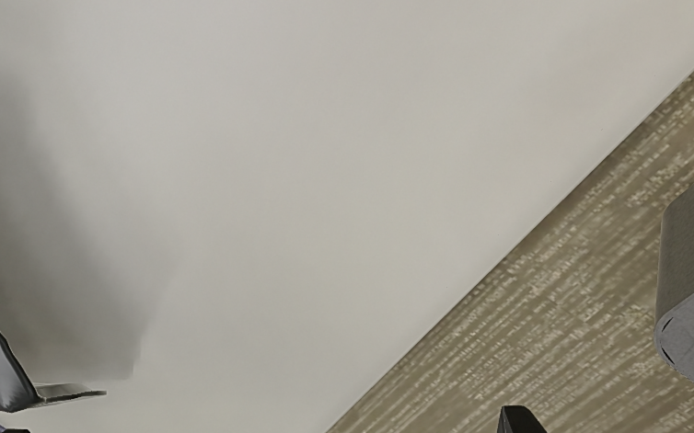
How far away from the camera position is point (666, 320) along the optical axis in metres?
0.900

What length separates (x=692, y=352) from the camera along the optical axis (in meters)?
0.914

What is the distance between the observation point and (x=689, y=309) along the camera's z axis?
88.6cm

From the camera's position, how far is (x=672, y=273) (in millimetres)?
937

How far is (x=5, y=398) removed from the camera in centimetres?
28.9
